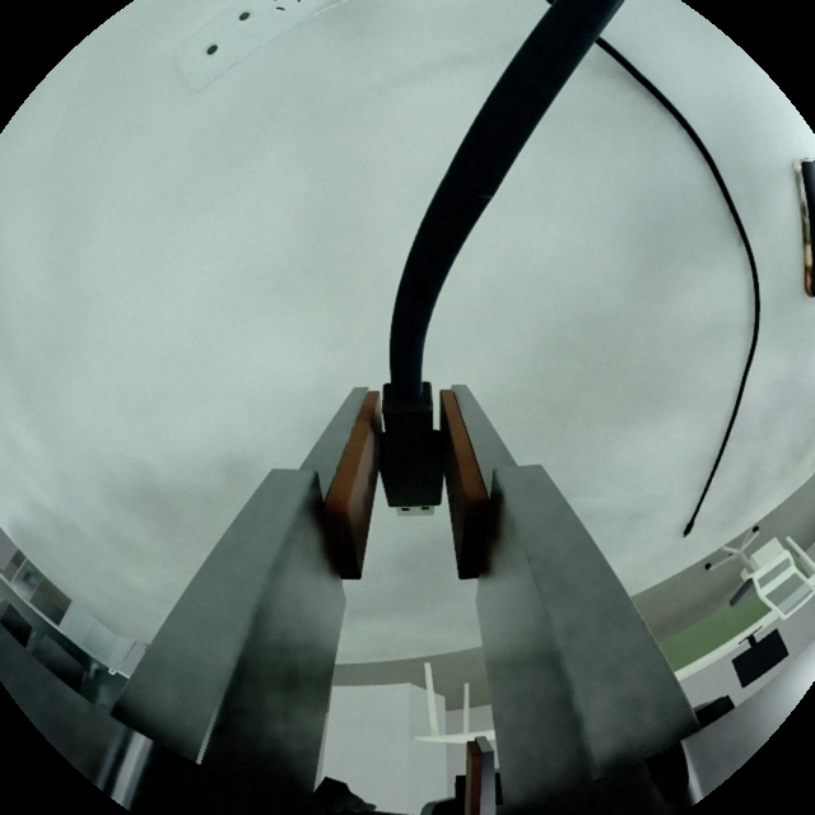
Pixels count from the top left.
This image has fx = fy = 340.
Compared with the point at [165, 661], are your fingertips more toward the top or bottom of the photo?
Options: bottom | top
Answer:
top
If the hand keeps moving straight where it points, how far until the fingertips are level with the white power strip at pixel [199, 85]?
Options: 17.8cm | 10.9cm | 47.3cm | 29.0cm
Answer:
10.9cm
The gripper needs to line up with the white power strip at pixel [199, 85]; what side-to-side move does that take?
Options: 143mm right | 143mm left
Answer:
143mm left
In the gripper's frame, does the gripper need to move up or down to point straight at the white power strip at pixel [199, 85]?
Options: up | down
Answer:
up
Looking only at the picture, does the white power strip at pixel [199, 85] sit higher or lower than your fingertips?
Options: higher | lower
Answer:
higher
